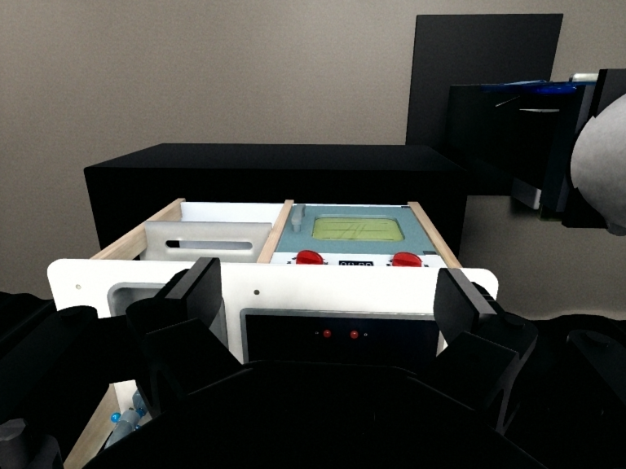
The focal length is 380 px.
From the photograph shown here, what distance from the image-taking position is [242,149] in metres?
1.11

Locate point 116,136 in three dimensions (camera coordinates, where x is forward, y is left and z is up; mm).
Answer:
(1249, 644, 323)

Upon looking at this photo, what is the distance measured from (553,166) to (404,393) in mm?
489

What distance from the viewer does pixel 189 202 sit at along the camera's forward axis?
0.84 m

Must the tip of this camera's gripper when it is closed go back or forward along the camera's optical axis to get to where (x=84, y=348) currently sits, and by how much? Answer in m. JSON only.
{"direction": "back", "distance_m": 0.058}

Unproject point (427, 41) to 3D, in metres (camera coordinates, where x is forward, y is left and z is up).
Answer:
(1.089, -0.328, 0.554)

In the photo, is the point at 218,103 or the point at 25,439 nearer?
the point at 25,439

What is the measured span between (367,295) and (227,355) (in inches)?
17.17

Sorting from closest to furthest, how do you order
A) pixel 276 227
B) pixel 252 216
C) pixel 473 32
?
pixel 276 227 → pixel 252 216 → pixel 473 32

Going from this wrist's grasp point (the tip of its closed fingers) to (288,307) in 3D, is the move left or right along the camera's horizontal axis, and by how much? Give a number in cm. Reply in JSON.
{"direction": "left", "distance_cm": 3.9}

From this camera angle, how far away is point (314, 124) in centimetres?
120.0

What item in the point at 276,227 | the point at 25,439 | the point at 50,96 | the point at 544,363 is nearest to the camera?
the point at 25,439

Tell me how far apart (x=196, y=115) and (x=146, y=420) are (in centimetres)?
91.4

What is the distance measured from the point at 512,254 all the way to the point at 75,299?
4.238ft

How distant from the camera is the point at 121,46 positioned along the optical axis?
1151 millimetres

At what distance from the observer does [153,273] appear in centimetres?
50.9

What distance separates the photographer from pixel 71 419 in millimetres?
93

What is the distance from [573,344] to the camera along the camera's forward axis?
9.6 cm

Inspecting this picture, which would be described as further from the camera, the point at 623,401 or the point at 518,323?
the point at 518,323

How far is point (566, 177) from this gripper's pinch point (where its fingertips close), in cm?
40.6

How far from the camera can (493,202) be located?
125.8 cm

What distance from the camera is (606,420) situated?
0.08 meters

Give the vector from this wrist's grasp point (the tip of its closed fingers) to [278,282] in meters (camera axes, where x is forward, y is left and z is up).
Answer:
(0.346, 0.052, -0.045)

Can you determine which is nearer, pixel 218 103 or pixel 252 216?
pixel 252 216

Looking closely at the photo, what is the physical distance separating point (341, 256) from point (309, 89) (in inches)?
30.16

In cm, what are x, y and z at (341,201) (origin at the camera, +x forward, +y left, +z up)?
(84.8, -6.4, 7.4)

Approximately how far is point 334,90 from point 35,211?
113.6 cm
